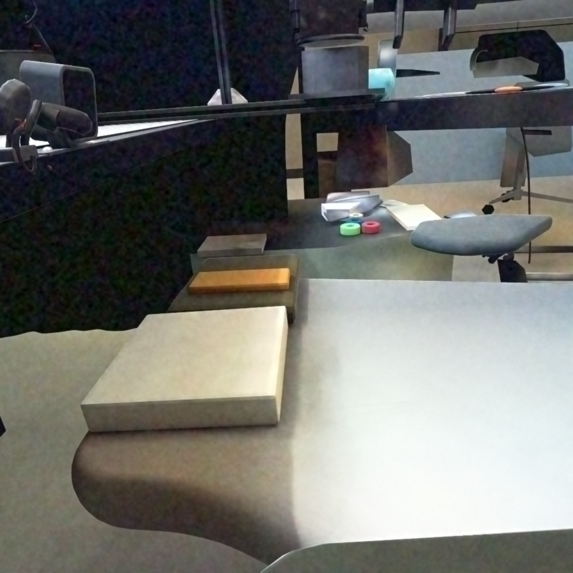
what depth is the grey box located at x=226, y=248 at
Round it. Around 30 in
What's the distance between the spot at x=169, y=325 and the spot at x=223, y=28? Round it. Around 24 in
does the orange rectangular block located at x=278, y=283 sit closer to the lens than the white box located at x=184, y=371 does
(yes/no) No
Please report the distance between the lens and the spot at x=209, y=421. Round it. Around 14 in
How far back from the lens is the spot at x=106, y=388? Round it. Around 14 in
Check which of the spot at x=118, y=314 and the spot at x=223, y=28 is farther from the camera. The spot at x=118, y=314
